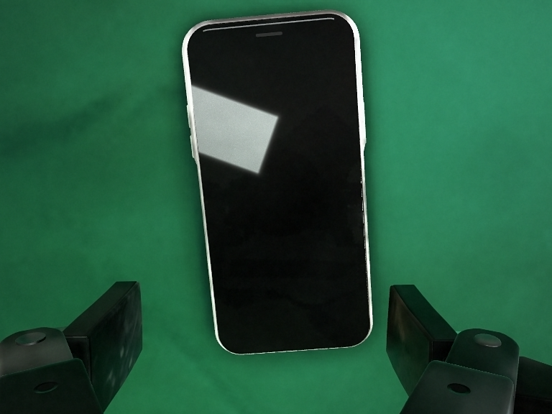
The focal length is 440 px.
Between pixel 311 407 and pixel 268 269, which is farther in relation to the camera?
pixel 311 407

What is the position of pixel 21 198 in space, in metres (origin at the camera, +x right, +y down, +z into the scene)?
(-0.118, -0.004, 0.205)

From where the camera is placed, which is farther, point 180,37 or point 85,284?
point 85,284

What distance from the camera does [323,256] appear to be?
0.648 feet

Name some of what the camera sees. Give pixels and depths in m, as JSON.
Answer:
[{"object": "black smartphone", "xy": [293, 229], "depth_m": 0.196}]

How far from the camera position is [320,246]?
19.7 centimetres

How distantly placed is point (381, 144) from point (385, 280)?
0.210ft

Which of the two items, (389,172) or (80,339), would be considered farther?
(389,172)

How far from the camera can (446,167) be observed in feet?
0.66

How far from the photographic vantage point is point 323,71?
0.606 feet

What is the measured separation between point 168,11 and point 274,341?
0.15 metres

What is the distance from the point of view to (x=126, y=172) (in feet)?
0.66

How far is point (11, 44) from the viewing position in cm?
19.2

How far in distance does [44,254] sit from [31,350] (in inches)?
5.59

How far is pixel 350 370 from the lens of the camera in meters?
0.22

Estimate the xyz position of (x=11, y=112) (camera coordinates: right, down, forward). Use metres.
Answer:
(-0.117, -0.042, 0.195)

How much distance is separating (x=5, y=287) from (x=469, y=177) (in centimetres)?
22.3

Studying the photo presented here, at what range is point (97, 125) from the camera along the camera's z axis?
198 millimetres
